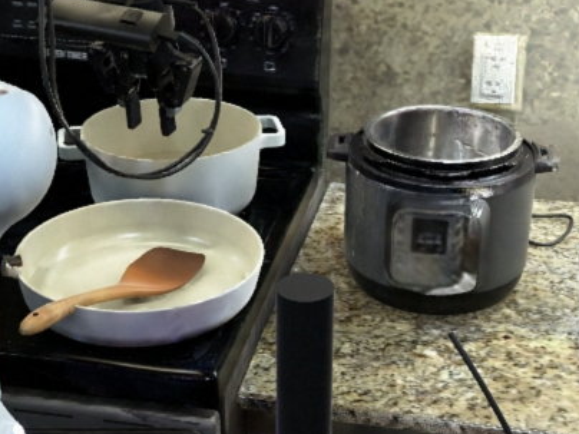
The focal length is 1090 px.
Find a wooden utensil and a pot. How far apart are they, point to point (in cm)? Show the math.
Wooden utensil: at (178, 269), depth ≈ 133.6 cm
Pot: at (440, 143), depth ≈ 150.0 cm
Difference across the image ≈ 37.9 cm
Depth difference = 150.0 − 133.6 = 16.4 cm
Distance = √(difference across the image² + depth difference²) = √(37.9² + 16.4²) = 41.3 cm
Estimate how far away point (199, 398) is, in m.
1.16
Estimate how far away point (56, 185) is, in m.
1.60
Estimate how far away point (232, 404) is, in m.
1.24
